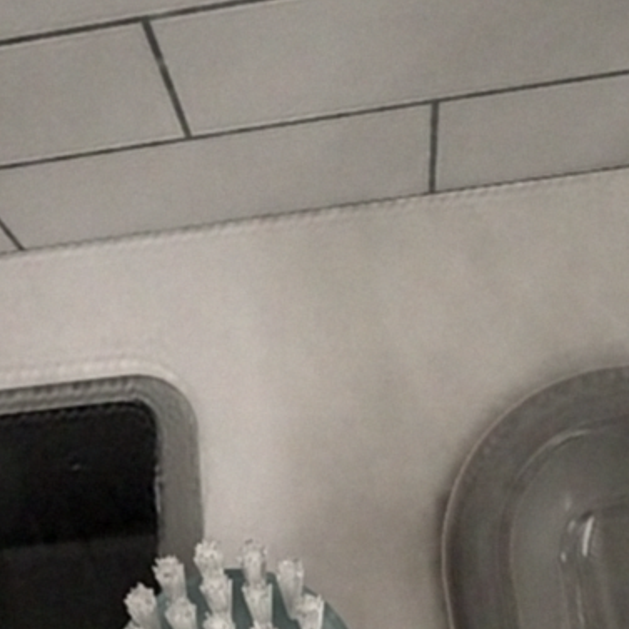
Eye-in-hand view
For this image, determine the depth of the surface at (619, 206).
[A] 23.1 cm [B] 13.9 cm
[A] 23.1 cm
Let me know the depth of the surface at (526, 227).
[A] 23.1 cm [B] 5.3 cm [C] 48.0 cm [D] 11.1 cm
[A] 23.1 cm
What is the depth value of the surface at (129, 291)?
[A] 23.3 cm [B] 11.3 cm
[A] 23.3 cm
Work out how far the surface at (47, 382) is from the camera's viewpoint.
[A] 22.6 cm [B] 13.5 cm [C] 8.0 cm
[A] 22.6 cm
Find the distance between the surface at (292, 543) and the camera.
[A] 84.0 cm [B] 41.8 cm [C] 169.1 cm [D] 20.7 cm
[D] 20.7 cm
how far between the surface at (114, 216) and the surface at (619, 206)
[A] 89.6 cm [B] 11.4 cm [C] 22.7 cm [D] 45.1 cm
[B] 11.4 cm
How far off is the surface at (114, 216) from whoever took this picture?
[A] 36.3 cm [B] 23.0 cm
[B] 23.0 cm
